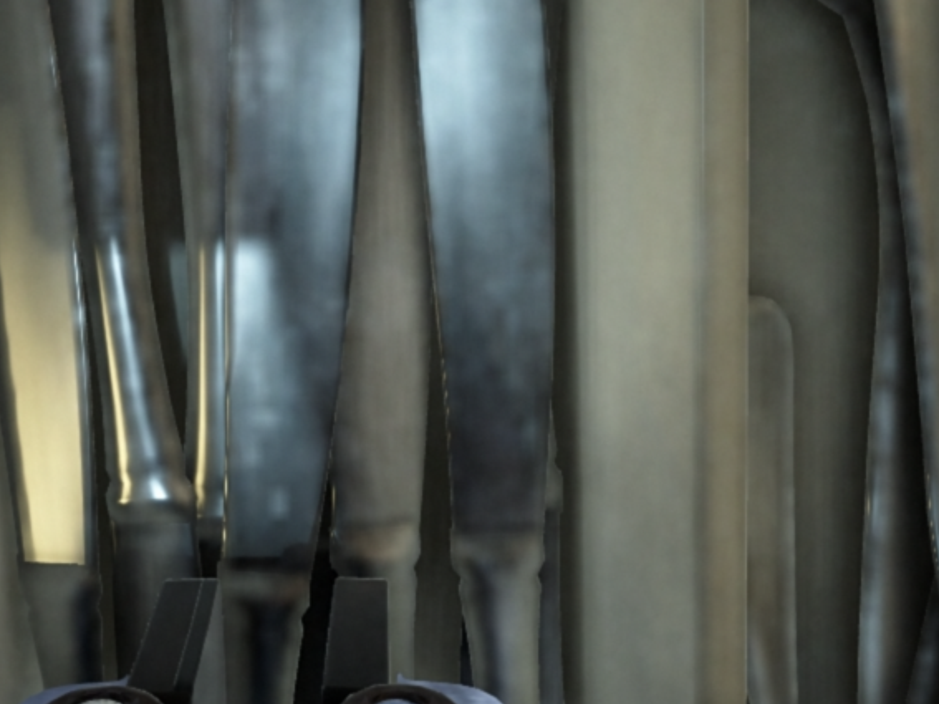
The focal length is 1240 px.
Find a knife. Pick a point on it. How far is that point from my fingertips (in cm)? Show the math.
Where the fingertips would meet: at (278, 652), depth ~ 15.8 cm
Knife: at (476, 83), depth ~ 15.5 cm
Ahead = object depth - fingertip depth = 15.5 - 15.8 = -0.3 cm
Right of the fingertips ~ 2.5 cm
Down from the fingertips ~ -7.2 cm
Total distance = sqrt(ahead**2 + right**2 + down**2) = sqrt((-0.3)**2 + 2.5**2 + (-7.2)**2) = 7.6 cm
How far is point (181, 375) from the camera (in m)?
0.17
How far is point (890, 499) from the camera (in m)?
0.17
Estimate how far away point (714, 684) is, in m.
0.14
